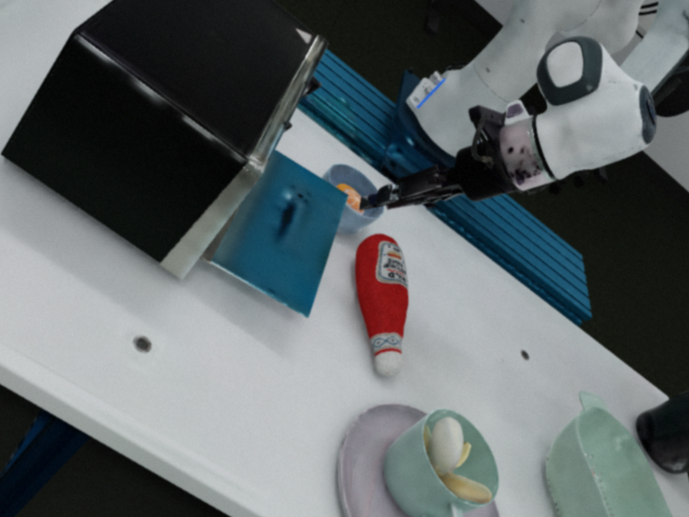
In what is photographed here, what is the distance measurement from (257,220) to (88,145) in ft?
0.845

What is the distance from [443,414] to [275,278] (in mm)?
277

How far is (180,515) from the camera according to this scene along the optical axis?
137.5 cm

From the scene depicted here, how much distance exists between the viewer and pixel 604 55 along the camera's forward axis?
920mm

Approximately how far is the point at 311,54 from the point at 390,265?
32.2 centimetres

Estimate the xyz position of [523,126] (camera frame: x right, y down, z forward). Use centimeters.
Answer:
(22.7, -16.8, 93.5)

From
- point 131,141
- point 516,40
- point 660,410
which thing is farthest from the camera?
point 660,410

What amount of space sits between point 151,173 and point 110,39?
0.144 m

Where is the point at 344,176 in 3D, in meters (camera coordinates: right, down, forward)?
(0.001, -0.136, 1.230)

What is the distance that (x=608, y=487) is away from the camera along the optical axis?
1.192 meters

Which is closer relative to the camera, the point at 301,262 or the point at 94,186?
the point at 94,186

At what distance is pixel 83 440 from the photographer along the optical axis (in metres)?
0.892

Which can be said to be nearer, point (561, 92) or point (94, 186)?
point (94, 186)

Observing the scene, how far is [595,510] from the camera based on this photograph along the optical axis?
1.027 m

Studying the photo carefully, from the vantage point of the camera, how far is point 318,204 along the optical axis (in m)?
1.088

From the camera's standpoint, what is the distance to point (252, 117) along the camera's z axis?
83.3 centimetres

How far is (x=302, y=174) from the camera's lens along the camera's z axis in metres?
1.115
